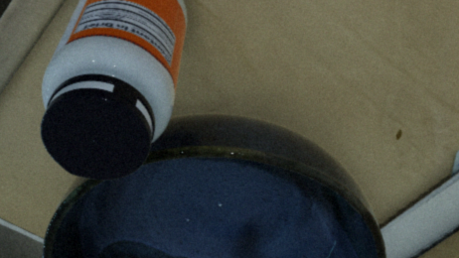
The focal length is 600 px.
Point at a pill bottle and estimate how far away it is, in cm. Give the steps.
Position in the image: (112, 117)
Opposite edges: (50, 60), (176, 82)
Size in the image = sqrt((176 - 50)^2 + (82 - 60)^2) = 128 px
Actual size ≈ 4.8 cm
Distance = focal length * actual size / size in the image = 600 * 4.8 / 128 = 22.5 cm
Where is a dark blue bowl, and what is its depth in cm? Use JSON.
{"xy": [296, 241], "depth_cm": 39.8}
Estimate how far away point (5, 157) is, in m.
0.355
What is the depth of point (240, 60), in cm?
31.9
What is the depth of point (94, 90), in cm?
20.9
